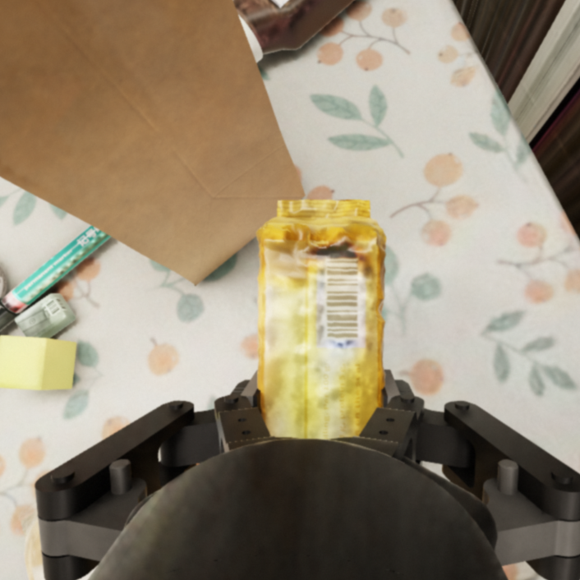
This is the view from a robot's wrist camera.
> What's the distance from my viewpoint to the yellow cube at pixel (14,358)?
33.2 cm.
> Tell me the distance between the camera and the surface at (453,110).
35.1 cm.
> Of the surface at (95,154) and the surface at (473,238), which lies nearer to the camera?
The surface at (95,154).
